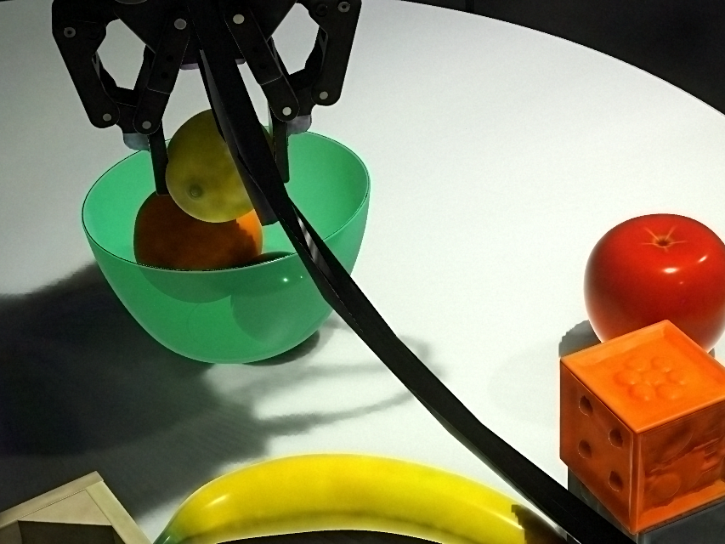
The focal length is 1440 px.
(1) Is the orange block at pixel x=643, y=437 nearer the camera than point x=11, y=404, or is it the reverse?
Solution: the orange block at pixel x=643, y=437
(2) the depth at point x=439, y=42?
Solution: 110 centimeters
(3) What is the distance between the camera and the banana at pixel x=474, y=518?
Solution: 62 centimeters
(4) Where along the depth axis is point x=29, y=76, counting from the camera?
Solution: 110 centimeters
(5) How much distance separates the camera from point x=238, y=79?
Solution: 39 centimeters
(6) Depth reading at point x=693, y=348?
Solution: 58 centimeters
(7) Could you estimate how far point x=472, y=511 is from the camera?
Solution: 62 centimeters
